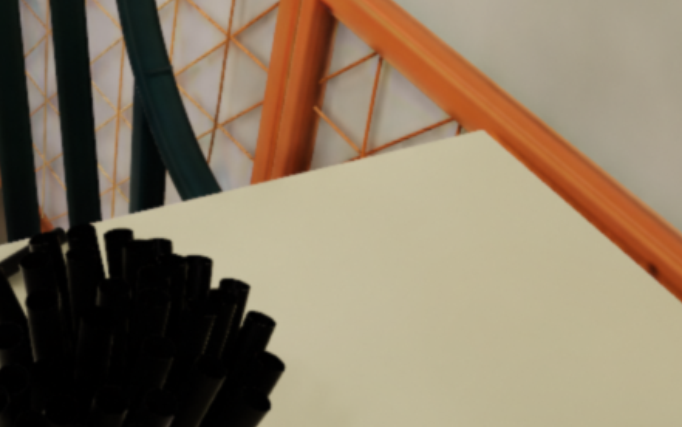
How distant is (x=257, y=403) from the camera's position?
16.92 inches

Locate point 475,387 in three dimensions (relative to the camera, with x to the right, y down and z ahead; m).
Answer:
(0.074, 0.097, 0.721)

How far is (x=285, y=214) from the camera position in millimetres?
818

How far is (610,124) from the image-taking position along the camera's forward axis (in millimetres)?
901

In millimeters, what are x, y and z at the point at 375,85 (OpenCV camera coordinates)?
(28, -108, 1090)

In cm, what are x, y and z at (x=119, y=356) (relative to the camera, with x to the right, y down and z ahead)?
(-7.8, 5.1, 44.5)

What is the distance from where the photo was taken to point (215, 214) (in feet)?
2.64

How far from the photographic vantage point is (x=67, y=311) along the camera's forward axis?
0.48m

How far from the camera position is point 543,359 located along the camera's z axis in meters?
0.75

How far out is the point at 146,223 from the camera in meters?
0.79

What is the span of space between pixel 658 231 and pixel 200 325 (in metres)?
0.49

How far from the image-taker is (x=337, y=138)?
46.81 inches

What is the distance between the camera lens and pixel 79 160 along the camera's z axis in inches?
43.78
